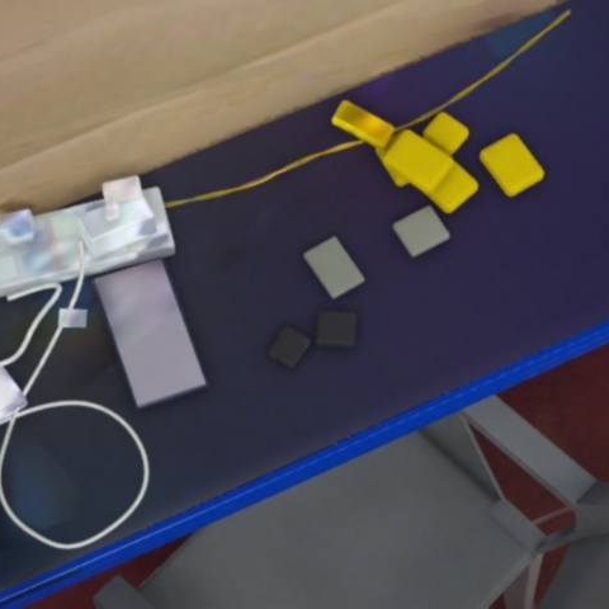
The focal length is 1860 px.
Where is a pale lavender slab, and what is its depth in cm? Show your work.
Pixel: (163, 369)
Opposite edges: (114, 345), (185, 320)
Apparent size = √((185 − 114)² + (345 − 320)²) = 75 px
Actual size ≈ 8.3 cm
Distance = focal length × actual size ÷ apparent size = 1860 × 8.3 ÷ 75 = 205.8 cm
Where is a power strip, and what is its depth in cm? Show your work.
Pixel: (19, 245)
Opposite edges: (55, 210), (72, 278)
Apparent size = √((72 − 55)² + (278 − 210)²) = 70 px
Actual size ≈ 8.2 cm
Distance = focal length × actual size ÷ apparent size = 1860 × 8.2 ÷ 70 = 217.9 cm
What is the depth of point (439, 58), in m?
2.238
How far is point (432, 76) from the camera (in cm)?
222.7
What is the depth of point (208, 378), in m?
2.061
